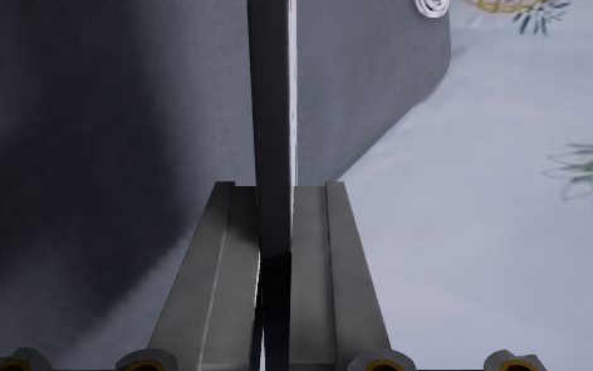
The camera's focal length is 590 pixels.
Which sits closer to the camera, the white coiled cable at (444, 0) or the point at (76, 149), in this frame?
The point at (76, 149).

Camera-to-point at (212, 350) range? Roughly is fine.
Approx. 4 inches.

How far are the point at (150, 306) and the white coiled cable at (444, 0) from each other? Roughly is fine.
Approx. 14 inches.

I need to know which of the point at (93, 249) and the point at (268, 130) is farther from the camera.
The point at (93, 249).

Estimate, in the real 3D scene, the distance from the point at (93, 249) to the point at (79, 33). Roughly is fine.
Approx. 4 inches.

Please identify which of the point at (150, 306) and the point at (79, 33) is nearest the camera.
The point at (79, 33).

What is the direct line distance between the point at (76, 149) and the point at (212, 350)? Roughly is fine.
Approx. 8 inches.

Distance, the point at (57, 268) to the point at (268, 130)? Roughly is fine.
Approx. 8 inches.

